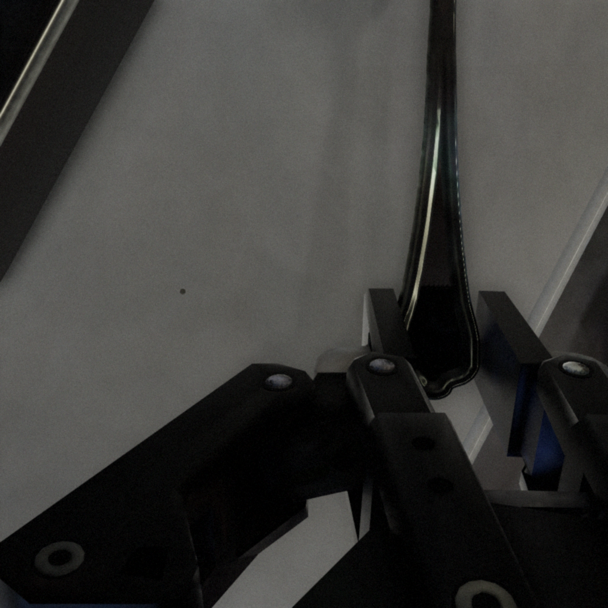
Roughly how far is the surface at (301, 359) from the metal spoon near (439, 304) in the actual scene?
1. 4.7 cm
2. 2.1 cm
1
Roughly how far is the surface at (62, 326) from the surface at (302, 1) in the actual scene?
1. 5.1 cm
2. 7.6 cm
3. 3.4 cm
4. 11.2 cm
4
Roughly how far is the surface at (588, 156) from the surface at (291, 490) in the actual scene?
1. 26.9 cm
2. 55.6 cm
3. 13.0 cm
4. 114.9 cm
3
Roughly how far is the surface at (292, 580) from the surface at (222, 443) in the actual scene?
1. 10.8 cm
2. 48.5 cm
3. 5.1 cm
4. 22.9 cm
1
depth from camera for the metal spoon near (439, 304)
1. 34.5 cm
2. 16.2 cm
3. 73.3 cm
2
